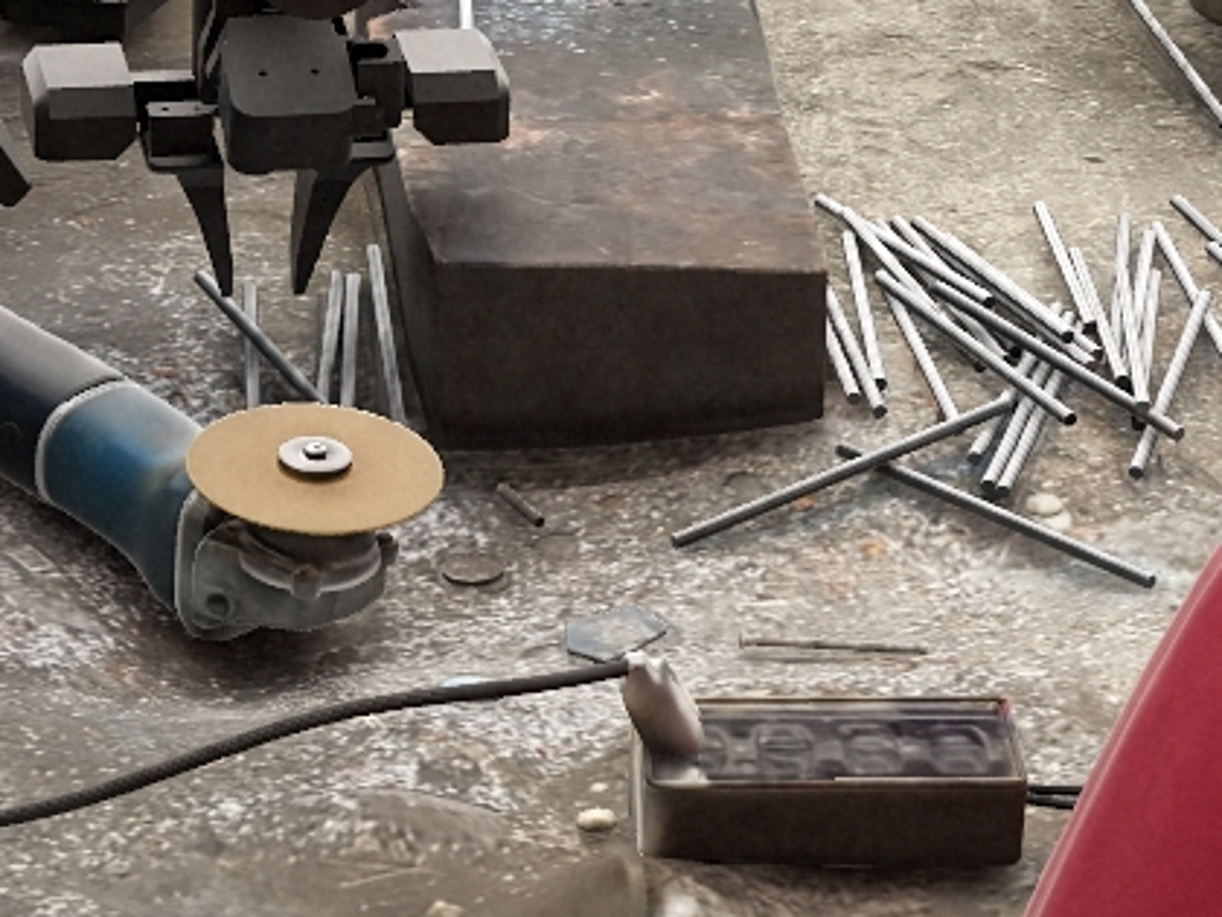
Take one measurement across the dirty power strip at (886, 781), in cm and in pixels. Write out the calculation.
Actual span ≈ 13.0 cm
Endpoints: (632, 753), (1026, 797)
Span in the image = √((1026 - 632)² + (797 - 753)²) = 396 px
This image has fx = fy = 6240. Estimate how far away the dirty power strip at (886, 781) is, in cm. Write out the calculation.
Depth = focal length · actual span / span in the image = 6240 · 13.0 / 396 = 204.8 cm
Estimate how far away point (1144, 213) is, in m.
2.62
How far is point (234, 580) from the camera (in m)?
2.27
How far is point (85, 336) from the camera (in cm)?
250.0
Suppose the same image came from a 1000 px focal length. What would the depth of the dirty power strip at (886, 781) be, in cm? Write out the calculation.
Depth = focal length · actual span / span in the image = 1000 · 13.0 / 396 = 32.8 cm
